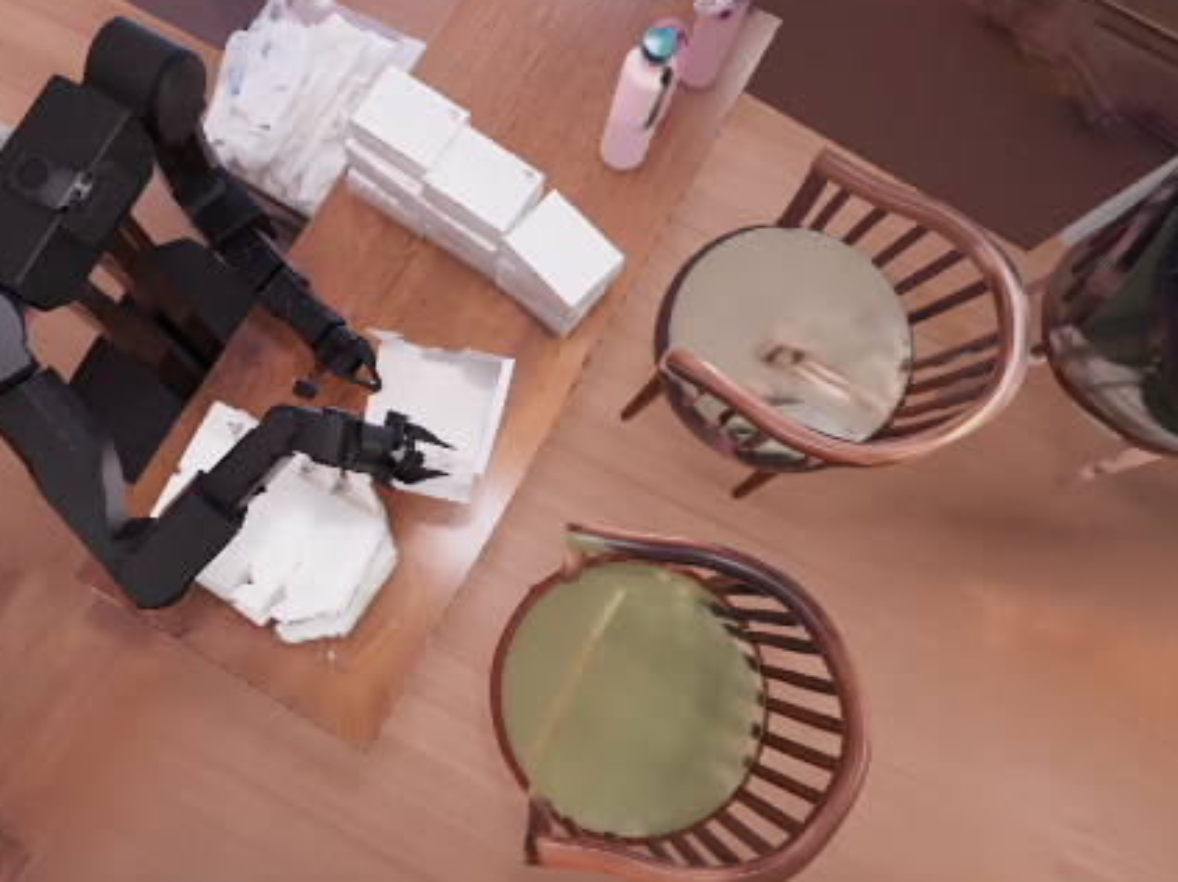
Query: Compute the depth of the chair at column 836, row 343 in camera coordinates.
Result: 1.77 m
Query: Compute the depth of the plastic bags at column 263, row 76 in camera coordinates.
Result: 1.81 m
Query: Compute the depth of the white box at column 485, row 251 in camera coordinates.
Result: 1.42 m
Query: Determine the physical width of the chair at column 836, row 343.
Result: 0.66 m
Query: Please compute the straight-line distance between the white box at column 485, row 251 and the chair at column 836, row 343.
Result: 0.84 m
